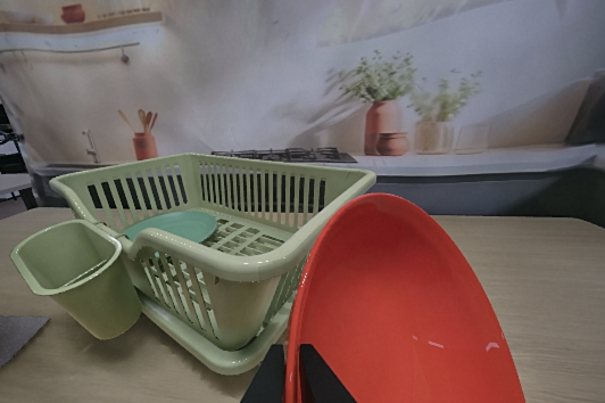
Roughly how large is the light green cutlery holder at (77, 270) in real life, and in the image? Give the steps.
Real span: about 15.3 cm
Opposite edges: (35, 232), (142, 307)
Span in pixels = sqrt((142 - 35)^2 + (307 - 232)^2) = 131 px
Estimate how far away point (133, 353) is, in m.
0.290
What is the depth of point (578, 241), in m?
0.471
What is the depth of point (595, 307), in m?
0.322
